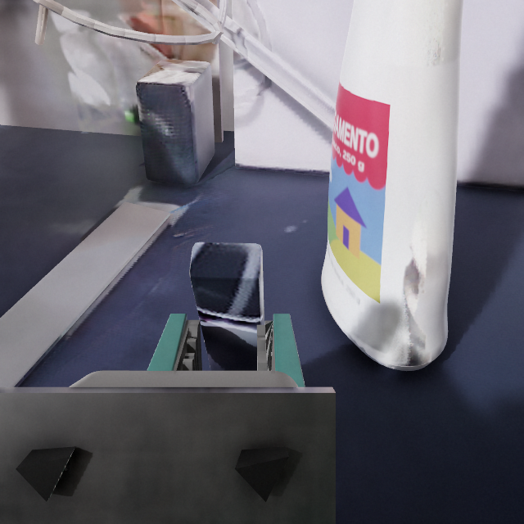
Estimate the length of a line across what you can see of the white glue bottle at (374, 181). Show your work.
Real size ≈ 4.8 cm
Edge pixels: (329, 179), (455, 186)
Size in the image = sqrt((455 - 329)^2 + (186 - 179)^2) = 126 px
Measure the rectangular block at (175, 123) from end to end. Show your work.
Real size ≈ 7.6 cm
Edge pixels: (173, 59), (178, 183)
Size in the image = sqrt((178 - 173)^2 + (183 - 59)^2) = 124 px
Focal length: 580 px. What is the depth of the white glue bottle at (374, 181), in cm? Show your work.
Distance = focal length * real size / size in the image = 580 * 4.8 / 126 = 22.1 cm
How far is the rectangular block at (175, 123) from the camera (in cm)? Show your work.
Distance = focal length * real size / size in the image = 580 * 7.6 / 124 = 35.5 cm
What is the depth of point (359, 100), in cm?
19.5
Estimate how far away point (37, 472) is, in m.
0.043
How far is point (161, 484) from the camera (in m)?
0.045
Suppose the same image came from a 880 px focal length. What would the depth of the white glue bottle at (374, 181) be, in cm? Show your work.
Distance = focal length * real size / size in the image = 880 * 4.8 / 126 = 33.5 cm
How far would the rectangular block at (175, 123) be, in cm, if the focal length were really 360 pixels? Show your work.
Distance = focal length * real size / size in the image = 360 * 7.6 / 124 = 22.1 cm
